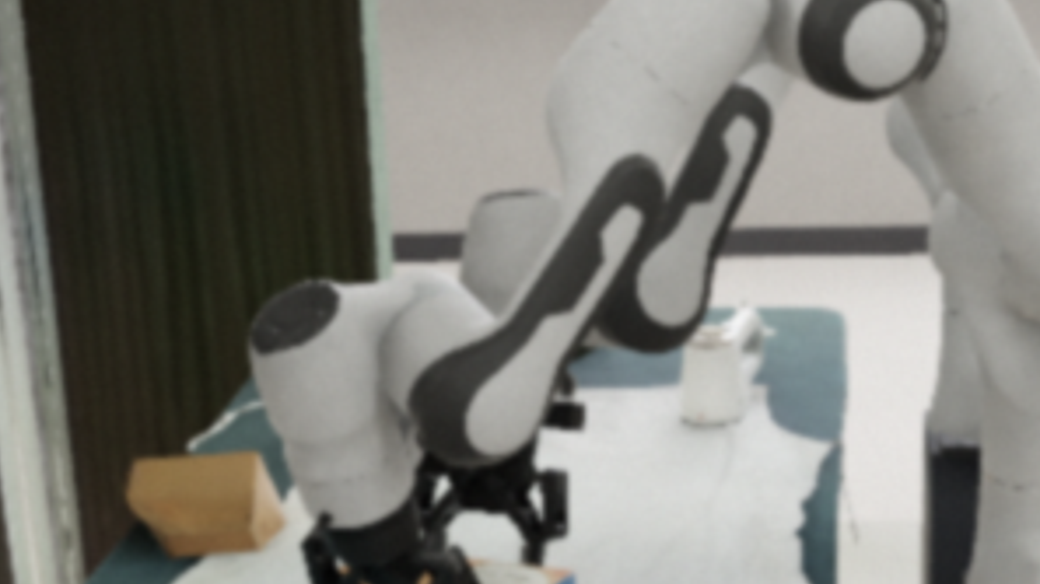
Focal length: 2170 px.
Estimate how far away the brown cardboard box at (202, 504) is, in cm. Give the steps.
Actual size ≈ 14.4 cm
Endpoints: (133, 510), (279, 499)
Size in pixels = √((279 − 133)² + (510 − 499)²) = 146 px
Depth = focal length × actual size / size in pixels = 2170 × 14.4 / 146 = 214.0 cm
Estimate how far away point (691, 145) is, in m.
1.85
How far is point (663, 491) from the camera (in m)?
2.26
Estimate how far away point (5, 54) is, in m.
2.88
